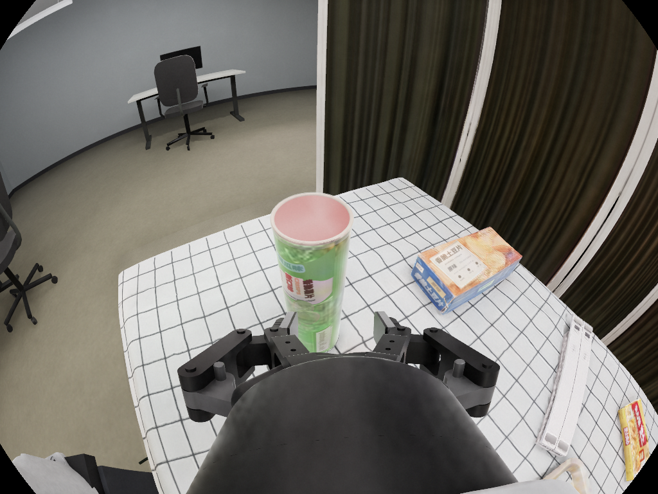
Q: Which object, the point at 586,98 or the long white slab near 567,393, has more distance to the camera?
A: The point at 586,98.
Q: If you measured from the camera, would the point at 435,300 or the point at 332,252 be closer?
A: The point at 332,252.
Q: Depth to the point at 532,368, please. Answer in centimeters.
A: 29.4cm.
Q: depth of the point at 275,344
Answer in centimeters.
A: 11.3cm.
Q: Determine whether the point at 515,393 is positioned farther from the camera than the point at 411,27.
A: No.
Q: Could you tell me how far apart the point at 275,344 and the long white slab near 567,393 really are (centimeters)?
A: 43.9cm.
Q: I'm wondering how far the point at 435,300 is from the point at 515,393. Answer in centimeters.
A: 19.6cm.
